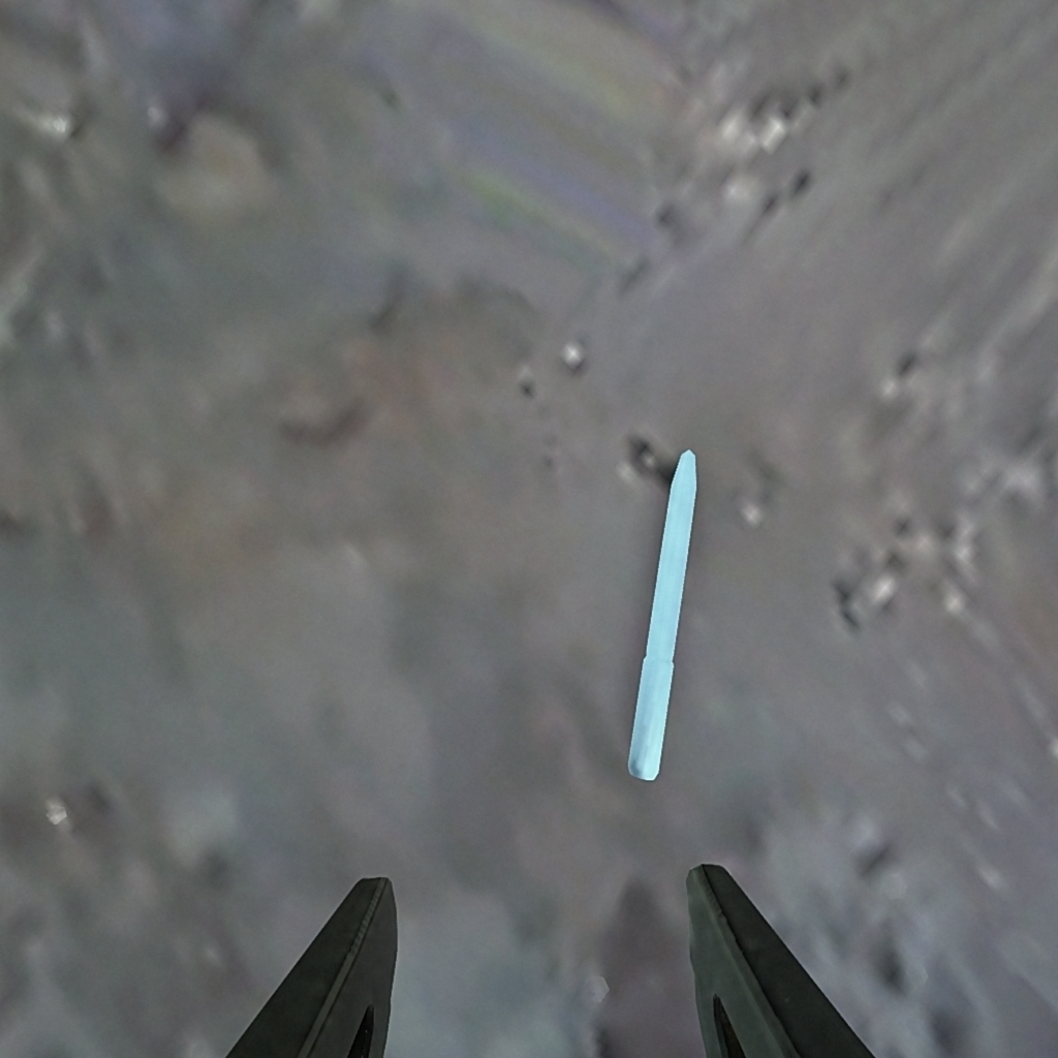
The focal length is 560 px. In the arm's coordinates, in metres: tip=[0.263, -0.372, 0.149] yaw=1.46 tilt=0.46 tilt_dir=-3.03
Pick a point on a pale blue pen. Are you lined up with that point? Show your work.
Pale blue pen: pixel (684, 496)
Going straight down, the gripper lands at: (569, 723)
Error right in the picture ≈ 0.040 m
Error up in the picture ≈ 0.076 m
Picture right, in the arm's axes = (cos(yaw), sin(yaw)) = (cos(1.46), sin(1.46)) = (0.111, 0.994)
Picture up, in the arm's axes = (-sin(yaw), cos(yaw)) = (-0.994, 0.111)
Move = error right × picture right + error up × picture up = 0.040 × (0.111, 0.994) + 0.076 × (-0.994, 0.111) = (-0.071, 0.048) m
Target = tip + move = (0.263, -0.372) + (-0.071, 0.048) = (0.192, -0.324) m
Length of the move = √((-0.071)² + 0.048²) = 0.086 m
Lined up (within 0.02 m)? 0.086 ≥ 0.02, so no
